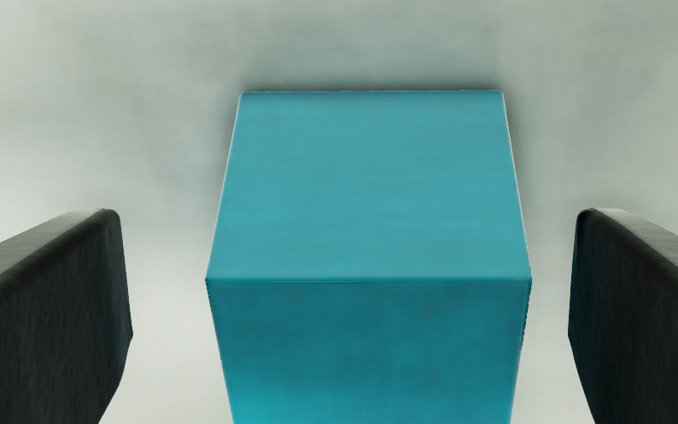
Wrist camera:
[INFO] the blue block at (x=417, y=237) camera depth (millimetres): 117
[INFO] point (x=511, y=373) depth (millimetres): 123
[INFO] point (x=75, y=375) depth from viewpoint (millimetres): 117
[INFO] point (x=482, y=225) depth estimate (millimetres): 118
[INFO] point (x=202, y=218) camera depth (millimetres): 160
